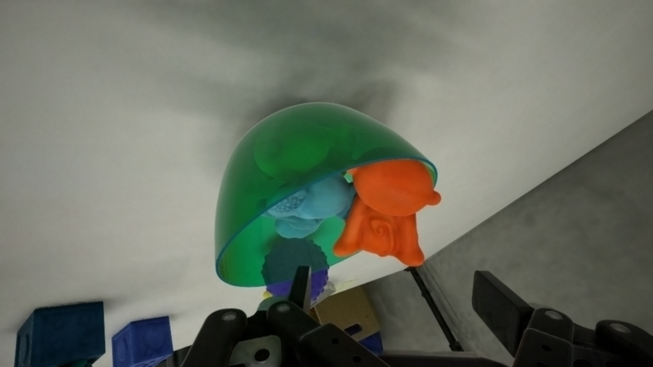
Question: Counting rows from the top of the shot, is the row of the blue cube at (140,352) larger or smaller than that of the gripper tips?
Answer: The row number is larger for the blue cube at (140,352).

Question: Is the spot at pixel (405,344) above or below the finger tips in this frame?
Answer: In the frame, the spot at pixel (405,344) is below the finger tips.

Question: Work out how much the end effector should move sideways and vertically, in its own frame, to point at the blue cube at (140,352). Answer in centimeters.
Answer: Move 28.4 cm to the left and 20.2 cm down.

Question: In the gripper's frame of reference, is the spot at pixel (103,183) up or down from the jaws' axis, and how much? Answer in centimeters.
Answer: The gripper's vertical error to the spot at pixel (103,183), expressed in its own frame, is 4.8 cm up.

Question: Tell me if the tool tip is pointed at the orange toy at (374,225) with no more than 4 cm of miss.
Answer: yes

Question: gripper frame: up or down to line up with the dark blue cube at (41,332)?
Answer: In the gripper frame, pointing straight at the dark blue cube at (41,332) requires the gripper to move down.

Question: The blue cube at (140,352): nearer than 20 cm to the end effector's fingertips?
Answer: no

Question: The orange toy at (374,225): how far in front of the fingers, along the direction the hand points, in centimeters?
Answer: That'd be 3.3 cm.

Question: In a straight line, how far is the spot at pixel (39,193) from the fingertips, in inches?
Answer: Approximately 8.2 in.

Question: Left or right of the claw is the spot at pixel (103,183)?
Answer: Left, I think.

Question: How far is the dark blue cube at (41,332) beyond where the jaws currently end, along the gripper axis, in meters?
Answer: Still 0.076 m.

